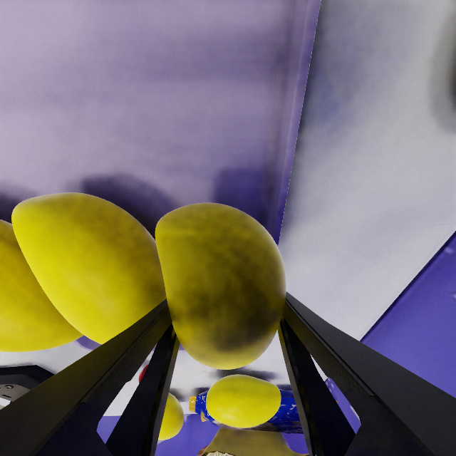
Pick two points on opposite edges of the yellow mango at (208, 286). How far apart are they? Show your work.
Real size ≈ 5.0 cm
Opposite edges: (166, 295), (284, 272)
Apparent size = sqrt((284 - 166)^2 + (295 - 272)^2) = 120 px
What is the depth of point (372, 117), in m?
0.083
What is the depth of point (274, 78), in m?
0.073
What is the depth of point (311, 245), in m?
0.127
